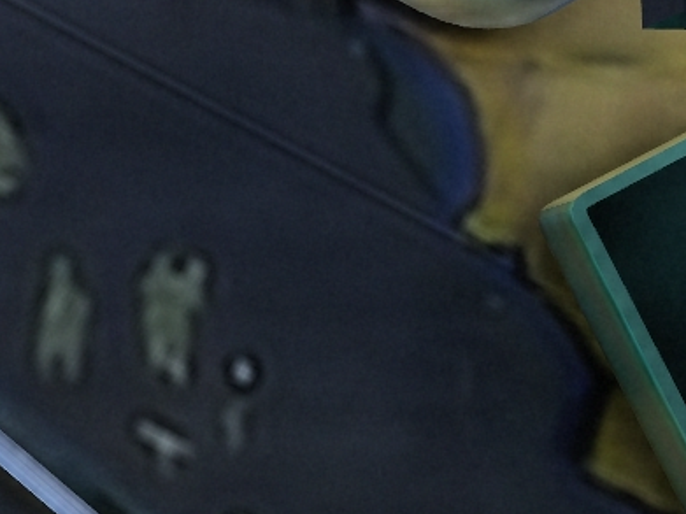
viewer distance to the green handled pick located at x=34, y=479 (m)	0.15
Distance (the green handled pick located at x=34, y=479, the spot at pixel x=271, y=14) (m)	0.07
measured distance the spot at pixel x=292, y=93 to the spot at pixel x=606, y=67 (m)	0.05
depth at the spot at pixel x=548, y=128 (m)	0.17
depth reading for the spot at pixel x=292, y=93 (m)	0.16
